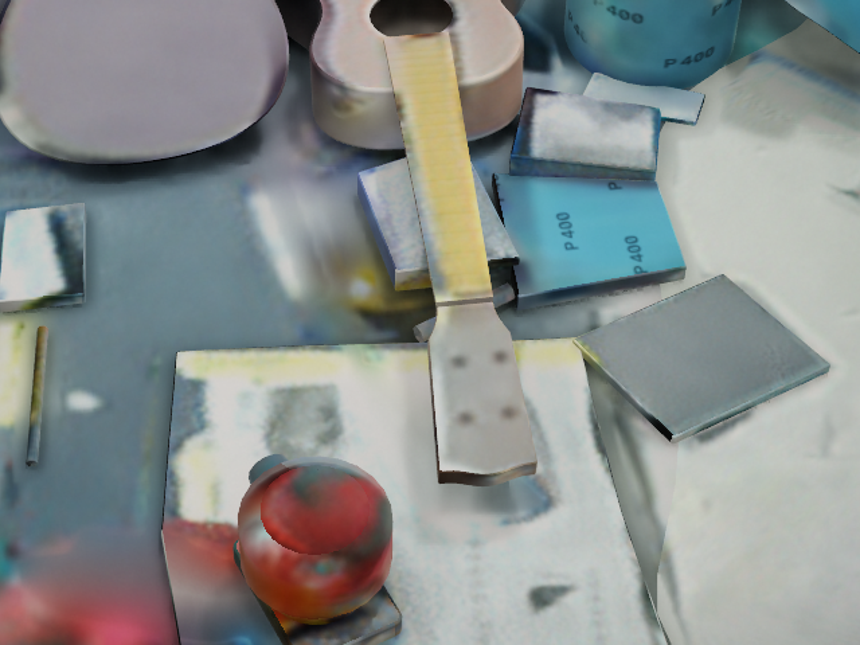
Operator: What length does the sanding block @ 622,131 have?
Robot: Approximately 0.11 m
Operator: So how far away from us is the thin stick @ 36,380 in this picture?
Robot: Approximately 1.65 m
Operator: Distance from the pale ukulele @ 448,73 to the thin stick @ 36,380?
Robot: Approximately 0.37 m
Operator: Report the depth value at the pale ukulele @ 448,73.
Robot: Approximately 1.73 m
